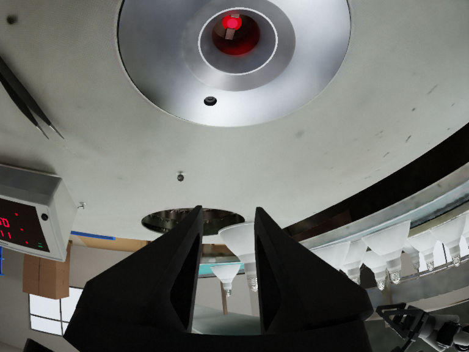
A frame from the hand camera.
fingertip plane to the white bulb seen at (392, 242) = 11 cm
gripper advance to level with the spot at (107, 134) = 4 cm
shift to point the gripper at the white bulb seen at (392, 242) = right 31 cm, down 19 cm
TCP line-up move for the spot at (277, 58) = right 3 cm, up 8 cm
EE-frame vertical error the spot at (107, 134) = up 3 cm
the spot at (389, 22) vertical alignment error from the tool axis, hand camera = up 11 cm
